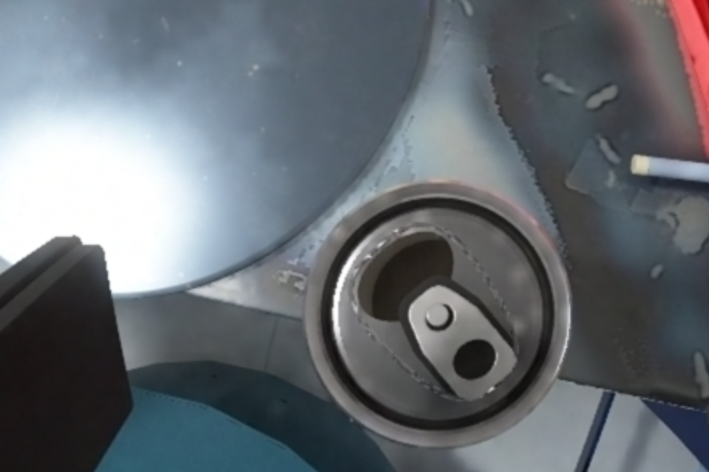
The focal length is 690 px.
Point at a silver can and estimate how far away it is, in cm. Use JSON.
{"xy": [387, 332], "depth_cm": 13.2}
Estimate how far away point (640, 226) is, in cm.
26.0
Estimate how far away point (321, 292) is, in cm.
13.0
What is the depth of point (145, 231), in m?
0.257
